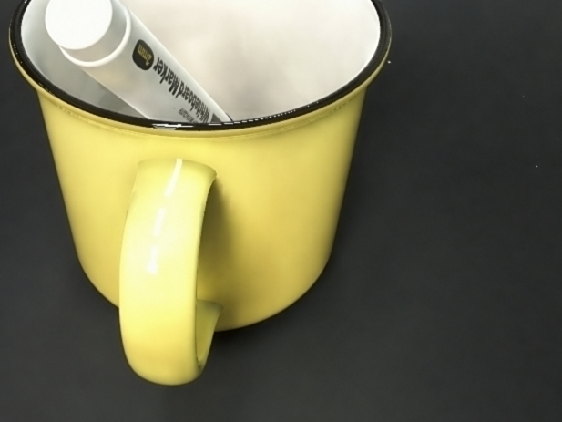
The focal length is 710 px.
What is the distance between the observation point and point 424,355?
8.43 inches

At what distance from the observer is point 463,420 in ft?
0.657

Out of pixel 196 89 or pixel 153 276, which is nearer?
pixel 153 276

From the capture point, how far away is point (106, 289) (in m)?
0.208

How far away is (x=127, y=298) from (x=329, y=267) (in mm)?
103

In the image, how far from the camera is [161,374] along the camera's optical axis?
6.17 inches

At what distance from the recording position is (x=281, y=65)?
233 mm

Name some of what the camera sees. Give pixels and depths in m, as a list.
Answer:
- white marker [158,85]: 0.147 m

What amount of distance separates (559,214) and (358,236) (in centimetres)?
7.6

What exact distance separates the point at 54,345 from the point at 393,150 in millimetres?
147

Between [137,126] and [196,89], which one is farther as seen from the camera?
[196,89]

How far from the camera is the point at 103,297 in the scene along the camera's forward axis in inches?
8.72

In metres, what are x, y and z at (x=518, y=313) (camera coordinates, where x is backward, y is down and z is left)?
(-0.227, 0.032, -0.075)

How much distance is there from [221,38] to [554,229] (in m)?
0.135

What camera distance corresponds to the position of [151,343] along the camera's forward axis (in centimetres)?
14.8

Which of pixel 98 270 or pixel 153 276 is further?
pixel 98 270

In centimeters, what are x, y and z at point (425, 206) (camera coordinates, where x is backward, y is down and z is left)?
(-25.9, -0.2, -5.2)

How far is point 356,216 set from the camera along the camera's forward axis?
253mm
